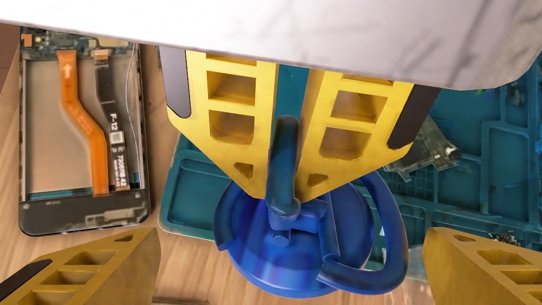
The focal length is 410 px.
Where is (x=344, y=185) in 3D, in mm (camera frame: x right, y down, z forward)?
(28, 13, 157)

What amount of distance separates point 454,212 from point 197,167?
17.6 centimetres

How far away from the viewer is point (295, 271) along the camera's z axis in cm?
13.3

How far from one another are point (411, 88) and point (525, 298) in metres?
0.055

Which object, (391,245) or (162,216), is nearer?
(391,245)

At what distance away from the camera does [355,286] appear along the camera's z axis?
0.121 m

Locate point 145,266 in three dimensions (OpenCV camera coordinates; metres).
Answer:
(-0.040, 0.036, 0.131)

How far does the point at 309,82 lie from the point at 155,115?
0.563 ft

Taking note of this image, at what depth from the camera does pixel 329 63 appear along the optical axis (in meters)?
0.022

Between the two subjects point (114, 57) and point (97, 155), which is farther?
point (114, 57)

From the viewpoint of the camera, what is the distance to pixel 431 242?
0.139 m

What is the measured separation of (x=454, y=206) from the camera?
0.922ft

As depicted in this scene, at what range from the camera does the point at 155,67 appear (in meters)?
0.276

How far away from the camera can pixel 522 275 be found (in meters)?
0.108

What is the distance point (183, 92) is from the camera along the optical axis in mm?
94

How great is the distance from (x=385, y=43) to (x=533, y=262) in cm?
11.7

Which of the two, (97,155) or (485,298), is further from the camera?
(97,155)
